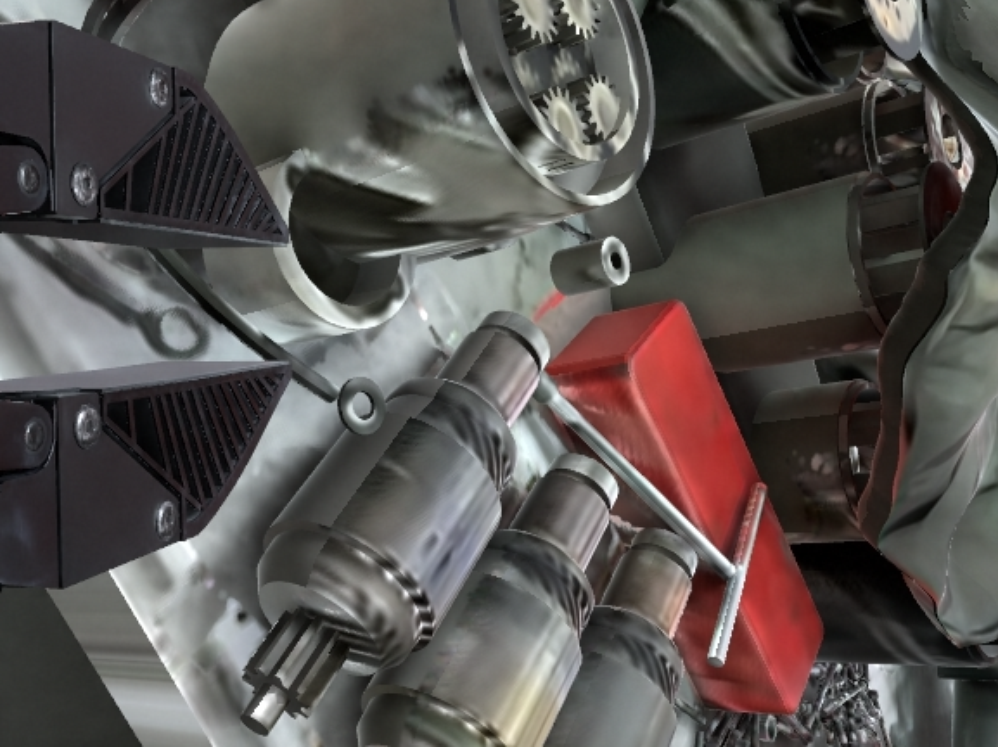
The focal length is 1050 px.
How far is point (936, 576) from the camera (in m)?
0.43
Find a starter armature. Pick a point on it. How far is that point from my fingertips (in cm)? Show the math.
Where the fingertips would meet: at (223, 304), depth: about 20.3 cm
Starter armature: at (377, 536), depth: about 29.0 cm
Forward = object depth - fingertip depth = 29.0 - 20.3 = 8.7 cm
Right of the fingertips: about 1.5 cm
Down from the fingertips: about 6.2 cm
Total distance = sqrt(forward^2 + right^2 + down^2) = sqrt(8.7^2 + 1.5^2 + 6.2^2) = 10.8 cm
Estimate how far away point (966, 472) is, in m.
0.43
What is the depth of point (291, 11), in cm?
27.2
